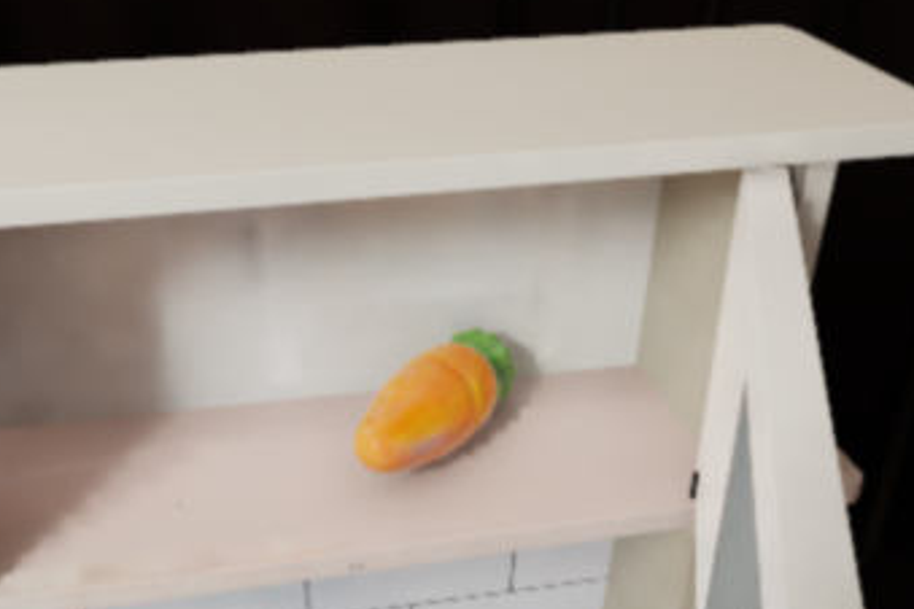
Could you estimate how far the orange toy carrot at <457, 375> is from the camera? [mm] 431 mm
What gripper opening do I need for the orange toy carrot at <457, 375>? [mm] 35 mm
